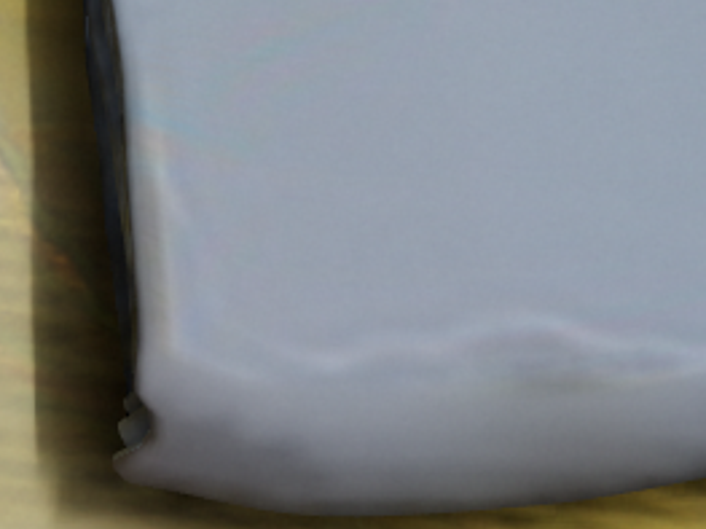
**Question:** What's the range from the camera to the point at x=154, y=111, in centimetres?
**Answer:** It's 18 centimetres away.

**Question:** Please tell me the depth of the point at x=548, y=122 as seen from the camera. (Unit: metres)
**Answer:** About 0.20 metres from the camera.

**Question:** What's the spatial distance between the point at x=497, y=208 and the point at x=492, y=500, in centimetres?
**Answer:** It comes to 3 centimetres.

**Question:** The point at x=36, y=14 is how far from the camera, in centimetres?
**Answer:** The depth is 21 centimetres.

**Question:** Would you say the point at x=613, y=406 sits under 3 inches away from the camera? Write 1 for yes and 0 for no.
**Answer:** 0

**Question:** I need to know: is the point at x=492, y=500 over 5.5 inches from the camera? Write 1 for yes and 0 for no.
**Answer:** 1

